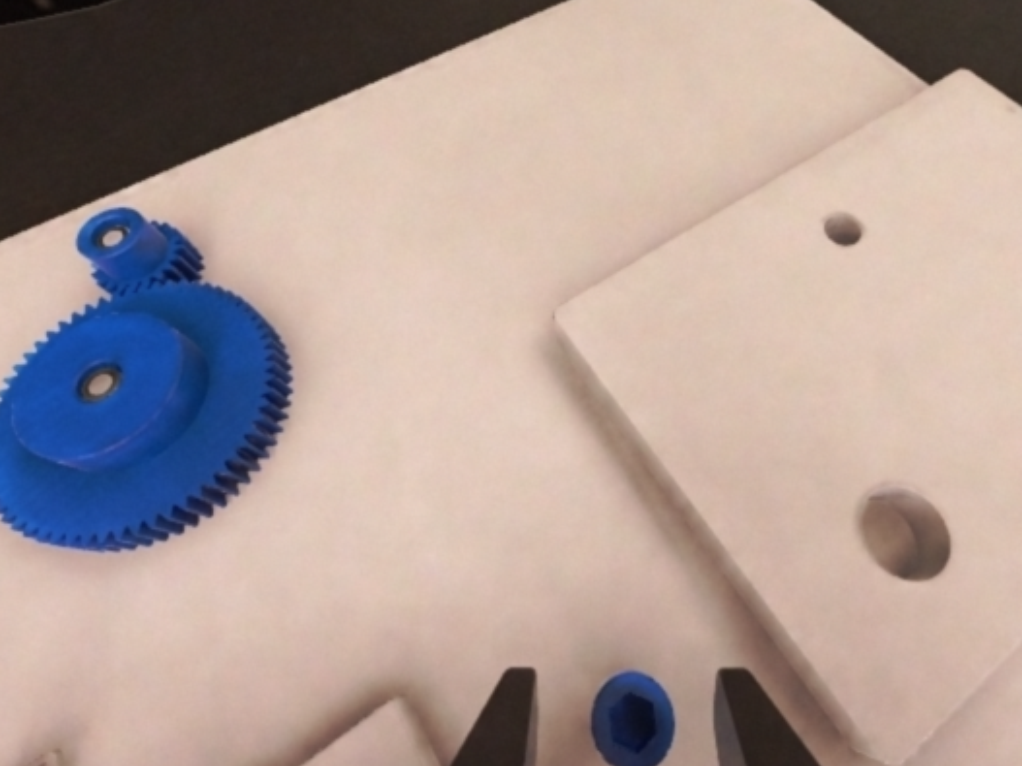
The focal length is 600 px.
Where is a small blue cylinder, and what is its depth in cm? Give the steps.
Location: (631, 704)
Edges: (589, 721), (674, 721)
Size in the image = 674 - 589 = 85 px
True size ≈ 1.3 cm
Depth = focal length · true size / size in the image = 600 · 1.3 / 85 = 9.2 cm
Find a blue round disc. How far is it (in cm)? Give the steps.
Location: (204, 404)
Edges: (58, 331), (213, 513)
Size in the image = √((213 - 58)² + (513 - 331)²) = 239 px
True size ≈ 5.2 cm
Depth = focal length · true size / size in the image = 600 · 5.2 / 239 = 13.1 cm
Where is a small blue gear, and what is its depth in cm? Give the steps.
Location: (173, 249)
Edges: (130, 207), (146, 286)
Size in the image = √((146 - 130)² + (286 - 207)²) = 81 px
True size ≈ 2.0 cm
Depth = focal length · true size / size in the image = 600 · 2.0 / 81 = 14.8 cm
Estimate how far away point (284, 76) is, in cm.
20.9
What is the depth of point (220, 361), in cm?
13.8
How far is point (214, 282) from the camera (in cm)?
16.0
